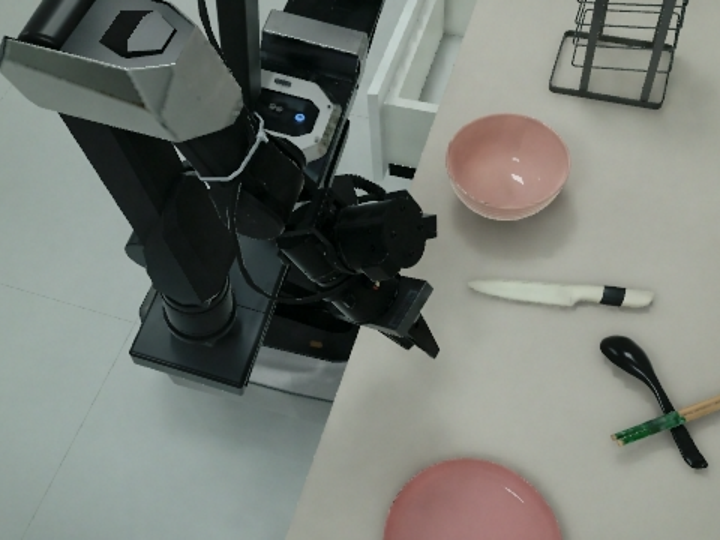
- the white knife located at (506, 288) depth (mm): 859
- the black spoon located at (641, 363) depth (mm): 778
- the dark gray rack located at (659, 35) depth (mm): 894
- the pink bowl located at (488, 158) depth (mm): 945
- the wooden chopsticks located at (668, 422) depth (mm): 750
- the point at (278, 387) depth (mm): 1400
